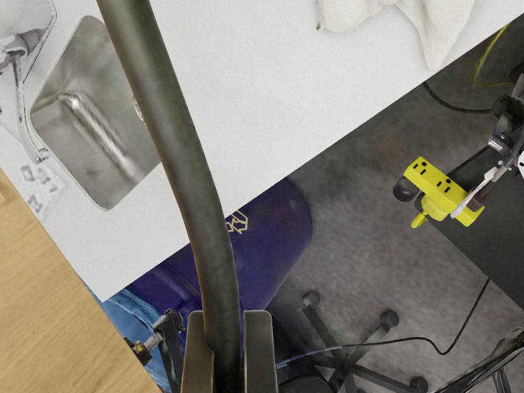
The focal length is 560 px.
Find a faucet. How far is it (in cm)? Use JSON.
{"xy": [28, 22], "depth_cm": 98.3}
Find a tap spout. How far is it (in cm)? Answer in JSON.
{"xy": [38, 155], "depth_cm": 94.5}
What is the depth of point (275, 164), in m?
0.863
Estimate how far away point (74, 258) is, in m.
1.355
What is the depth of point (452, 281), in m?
1.846
